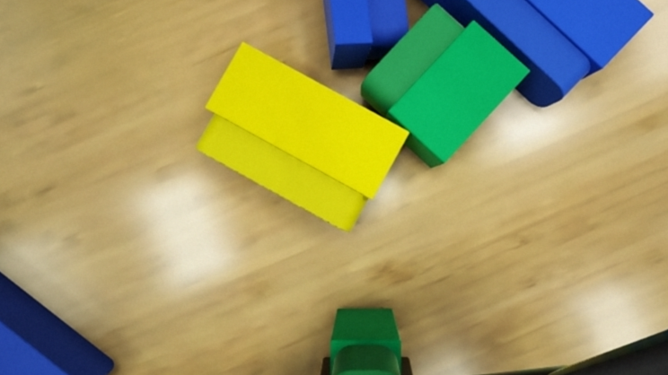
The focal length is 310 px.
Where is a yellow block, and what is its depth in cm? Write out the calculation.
Location: (279, 152)
Opposite edges: (213, 92), (380, 183)
Size in pixels = √((380 - 213)² + (183 - 92)²) = 190 px
Actual size ≈ 9.4 cm
Depth = focal length · actual size / size in pixels = 310 · 9.4 / 190 = 15.3 cm
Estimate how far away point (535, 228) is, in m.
0.18
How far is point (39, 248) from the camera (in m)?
0.18
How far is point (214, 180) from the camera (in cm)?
18.6
